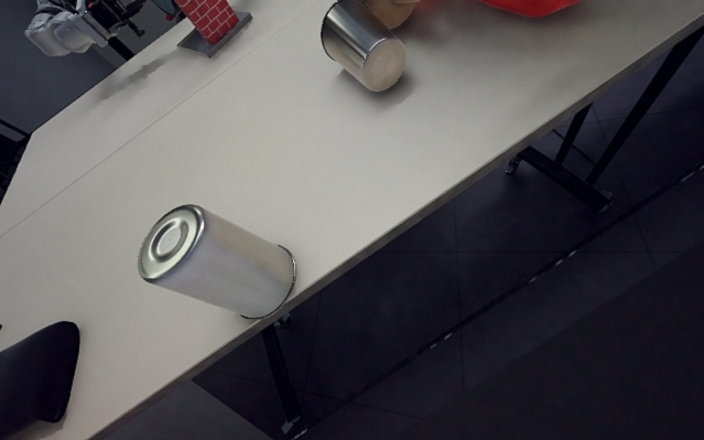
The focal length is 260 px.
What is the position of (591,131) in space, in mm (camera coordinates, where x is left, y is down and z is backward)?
(-862, -319, -961)

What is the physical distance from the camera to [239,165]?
0.965 ft

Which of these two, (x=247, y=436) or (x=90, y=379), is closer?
(x=90, y=379)

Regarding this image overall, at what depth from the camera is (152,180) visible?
347 mm

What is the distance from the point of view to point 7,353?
0.25 meters

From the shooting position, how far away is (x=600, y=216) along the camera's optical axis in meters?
0.83

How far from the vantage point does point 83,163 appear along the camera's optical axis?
1.496ft

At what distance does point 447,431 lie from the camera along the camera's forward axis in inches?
28.43

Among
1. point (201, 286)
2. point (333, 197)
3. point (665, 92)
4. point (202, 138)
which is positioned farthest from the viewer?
point (665, 92)

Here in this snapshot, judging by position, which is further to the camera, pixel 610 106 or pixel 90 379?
pixel 610 106

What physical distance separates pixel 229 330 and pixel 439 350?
30.66 inches

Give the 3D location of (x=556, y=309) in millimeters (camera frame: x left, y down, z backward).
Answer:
(-586, 256, -762)

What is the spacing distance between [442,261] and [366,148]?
2.582 ft

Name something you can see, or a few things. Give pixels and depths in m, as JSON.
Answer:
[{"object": "wall", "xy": [221, 24], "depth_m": 0.460}, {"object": "silver metal cup", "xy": [370, 60], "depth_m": 0.232}]

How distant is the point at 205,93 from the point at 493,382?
3.129ft

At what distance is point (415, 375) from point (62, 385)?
0.80m

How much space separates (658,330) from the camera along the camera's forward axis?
672 mm

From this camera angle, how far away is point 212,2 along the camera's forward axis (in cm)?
43.7
